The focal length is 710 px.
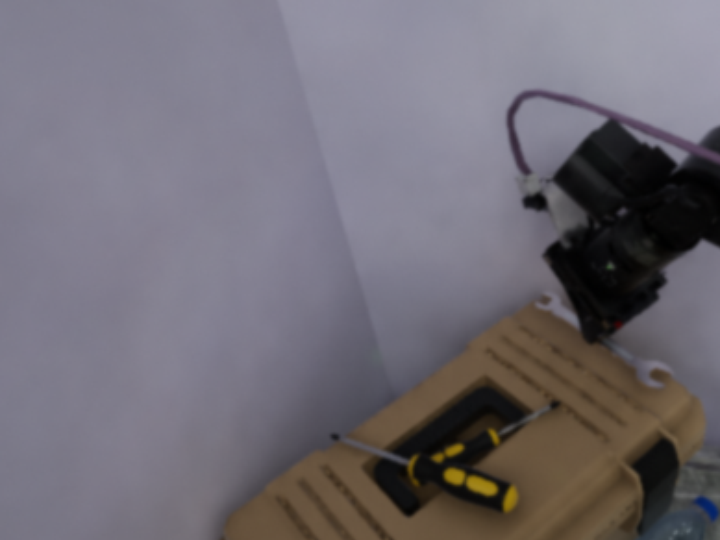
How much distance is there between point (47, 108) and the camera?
48.5cm

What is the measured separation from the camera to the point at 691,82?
626 mm

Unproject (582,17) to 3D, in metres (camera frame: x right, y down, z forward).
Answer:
(0.199, -0.226, 0.622)

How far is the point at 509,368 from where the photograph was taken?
0.743m

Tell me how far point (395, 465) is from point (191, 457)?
188 mm

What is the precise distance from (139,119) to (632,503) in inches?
21.30

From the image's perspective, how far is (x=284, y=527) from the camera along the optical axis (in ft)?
2.166

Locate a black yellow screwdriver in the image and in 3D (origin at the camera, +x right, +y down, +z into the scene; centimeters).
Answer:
(461, 448), at (9.9, 17.2, 67.1)

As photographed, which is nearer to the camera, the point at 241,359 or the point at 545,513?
the point at 545,513

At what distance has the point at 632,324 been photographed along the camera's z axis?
825 mm

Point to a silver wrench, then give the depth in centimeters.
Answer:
(608, 343), 70.4 centimeters

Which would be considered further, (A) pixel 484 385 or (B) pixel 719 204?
(A) pixel 484 385

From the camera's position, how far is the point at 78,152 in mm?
510

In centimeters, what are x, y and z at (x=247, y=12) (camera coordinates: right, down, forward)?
(-9.9, -23.1, 65.8)

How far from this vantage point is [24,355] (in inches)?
19.04

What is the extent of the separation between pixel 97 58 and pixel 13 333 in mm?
196

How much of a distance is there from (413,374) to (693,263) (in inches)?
16.31

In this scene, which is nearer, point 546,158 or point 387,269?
point 546,158

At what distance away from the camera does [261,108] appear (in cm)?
69.6
